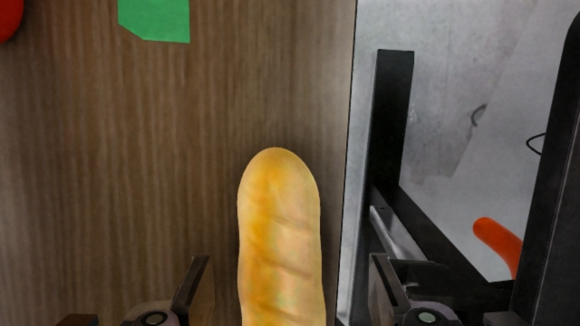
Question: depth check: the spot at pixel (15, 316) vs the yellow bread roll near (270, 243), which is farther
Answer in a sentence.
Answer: Of the spot at pixel (15, 316) and the yellow bread roll near (270, 243), the one sitting further away is the spot at pixel (15, 316).

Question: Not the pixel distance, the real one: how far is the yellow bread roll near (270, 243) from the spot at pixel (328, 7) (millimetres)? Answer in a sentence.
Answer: The direct distance between the yellow bread roll near (270, 243) and the spot at pixel (328, 7) works out to 83 millimetres.

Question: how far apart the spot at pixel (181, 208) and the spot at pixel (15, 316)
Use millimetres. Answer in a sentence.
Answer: As the crow flies, the spot at pixel (181, 208) to the spot at pixel (15, 316) is 86 millimetres.

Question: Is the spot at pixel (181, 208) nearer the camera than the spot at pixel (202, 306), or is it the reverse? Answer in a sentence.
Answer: When the spot at pixel (181, 208) and the spot at pixel (202, 306) are compared by distance to the camera, the closer is the spot at pixel (202, 306).

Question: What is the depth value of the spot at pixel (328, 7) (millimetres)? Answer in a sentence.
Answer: In camera coordinates, the spot at pixel (328, 7) has a depth of 141 millimetres.

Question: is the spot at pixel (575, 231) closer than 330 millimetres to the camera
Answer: Yep.

